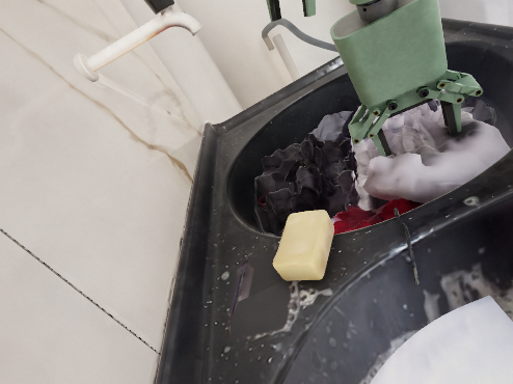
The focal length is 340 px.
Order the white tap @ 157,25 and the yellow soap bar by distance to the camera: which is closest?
The yellow soap bar
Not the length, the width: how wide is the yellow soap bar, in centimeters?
5.1 cm
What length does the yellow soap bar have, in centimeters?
7.5 cm
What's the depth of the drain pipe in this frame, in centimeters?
144.9 cm
